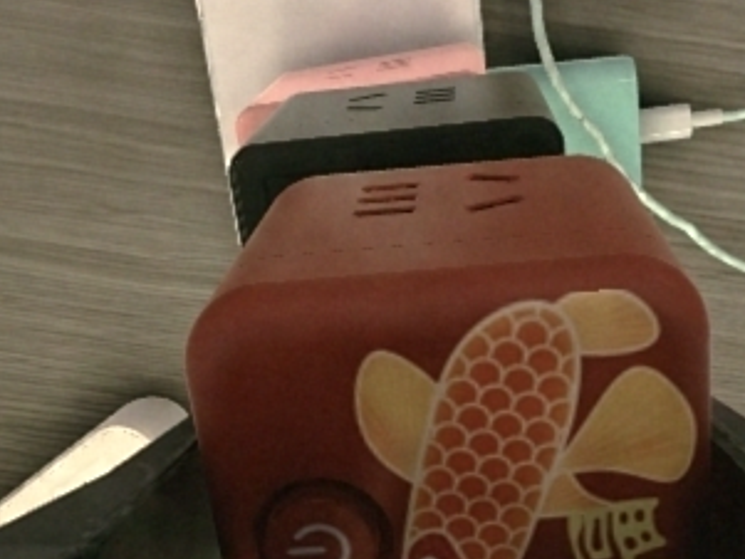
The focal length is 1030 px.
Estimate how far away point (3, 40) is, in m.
0.315
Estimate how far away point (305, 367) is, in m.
0.107
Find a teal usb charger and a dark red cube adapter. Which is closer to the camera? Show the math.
Teal usb charger: at (612, 75), depth ≈ 29.3 cm
Dark red cube adapter: at (523, 448), depth ≈ 11.0 cm
Compare the depths: 11.0 < 29.3
Closer to the camera: dark red cube adapter
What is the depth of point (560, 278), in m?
0.106
